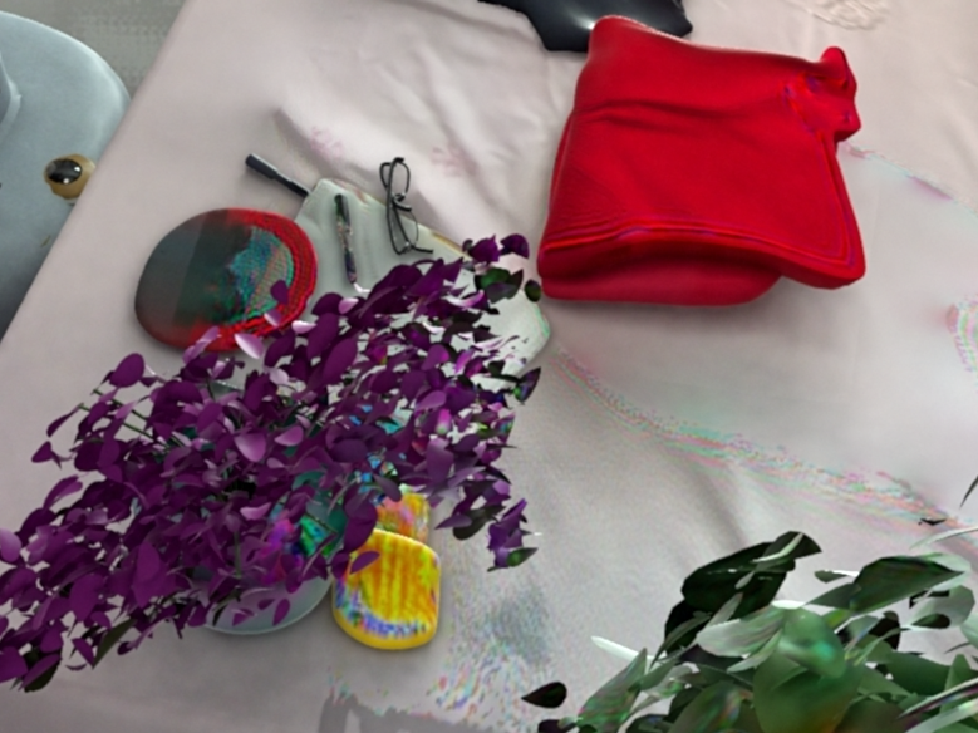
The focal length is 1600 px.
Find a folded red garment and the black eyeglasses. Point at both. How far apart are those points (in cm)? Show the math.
Folded red garment: pixel (697, 146), depth ~ 161.7 cm
Black eyeglasses: pixel (402, 239), depth ~ 159.3 cm
Difference in the image plane ~ 31.3 cm
Depth difference = 161.7 - 159.3 = 2.4 cm
Straight-line distance = sqrt(difference in the image plane**2 + depth difference**2) = sqrt(31.3**2 + 2.4**2) = 31.4 cm
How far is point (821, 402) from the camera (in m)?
1.520
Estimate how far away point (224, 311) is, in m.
1.525
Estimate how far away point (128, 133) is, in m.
1.664
